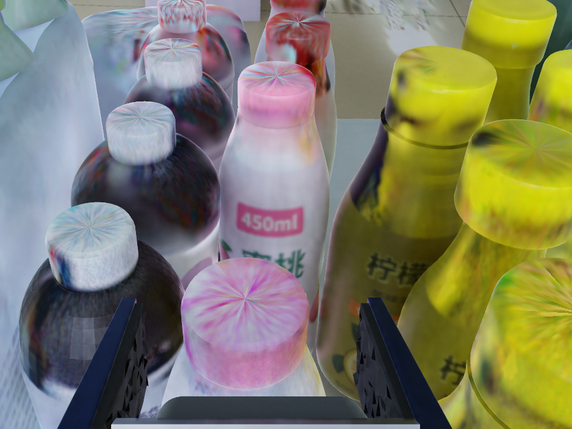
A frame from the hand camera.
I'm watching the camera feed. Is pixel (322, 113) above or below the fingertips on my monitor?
Above

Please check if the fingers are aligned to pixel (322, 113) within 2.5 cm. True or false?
False

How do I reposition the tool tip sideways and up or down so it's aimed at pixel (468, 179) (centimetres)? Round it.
8 cm to the right; 3 cm up

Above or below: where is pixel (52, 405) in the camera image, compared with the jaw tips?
Below

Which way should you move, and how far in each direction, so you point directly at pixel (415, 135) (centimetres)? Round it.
7 cm to the right; 3 cm up

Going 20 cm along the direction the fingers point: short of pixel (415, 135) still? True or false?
False

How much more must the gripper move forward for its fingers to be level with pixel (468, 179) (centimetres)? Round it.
6 cm

